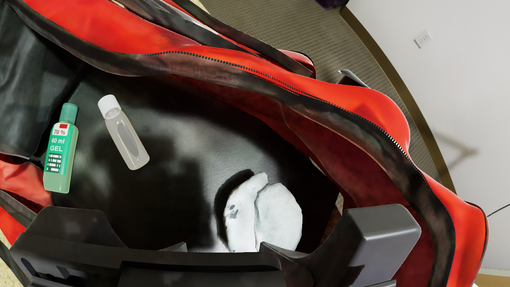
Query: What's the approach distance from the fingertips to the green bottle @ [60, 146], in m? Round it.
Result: Approx. 0.12 meters.
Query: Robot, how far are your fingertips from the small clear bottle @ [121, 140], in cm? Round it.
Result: Approx. 17 centimeters.
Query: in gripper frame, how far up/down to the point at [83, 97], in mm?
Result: Up 54 millimeters.
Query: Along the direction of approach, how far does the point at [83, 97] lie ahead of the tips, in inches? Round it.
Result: Approx. 8 inches.
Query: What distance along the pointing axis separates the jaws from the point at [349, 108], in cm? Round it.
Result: Approx. 2 centimeters.
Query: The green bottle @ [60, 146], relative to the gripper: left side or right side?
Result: Left.
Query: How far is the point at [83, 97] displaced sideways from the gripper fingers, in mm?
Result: Left 193 millimeters.
